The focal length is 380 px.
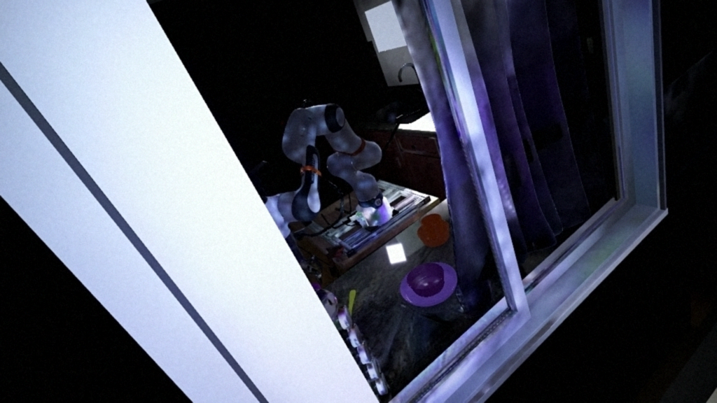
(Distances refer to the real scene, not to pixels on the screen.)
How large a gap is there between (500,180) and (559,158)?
244 mm

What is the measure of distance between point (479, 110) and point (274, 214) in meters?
0.643

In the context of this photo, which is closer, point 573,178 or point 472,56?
point 472,56

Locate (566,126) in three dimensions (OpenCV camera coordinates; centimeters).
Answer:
(53.4, -19.2, 97.0)

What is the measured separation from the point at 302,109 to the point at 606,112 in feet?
4.533

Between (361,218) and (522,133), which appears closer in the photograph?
(522,133)

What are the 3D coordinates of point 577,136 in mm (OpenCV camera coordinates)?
(600, -179, 1033)

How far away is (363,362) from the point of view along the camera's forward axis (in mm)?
819

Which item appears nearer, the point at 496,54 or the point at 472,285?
the point at 496,54

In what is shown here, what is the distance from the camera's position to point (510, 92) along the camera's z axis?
89.8cm

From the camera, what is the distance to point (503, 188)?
2.983ft

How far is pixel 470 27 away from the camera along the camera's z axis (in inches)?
31.43

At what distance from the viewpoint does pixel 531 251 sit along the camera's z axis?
1.121 metres

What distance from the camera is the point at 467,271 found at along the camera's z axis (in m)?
1.070

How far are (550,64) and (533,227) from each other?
1.403 ft

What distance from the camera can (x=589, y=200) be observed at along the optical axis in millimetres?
1140

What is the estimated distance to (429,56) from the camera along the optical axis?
0.767m

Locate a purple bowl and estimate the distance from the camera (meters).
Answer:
(420, 283), 1.222 meters
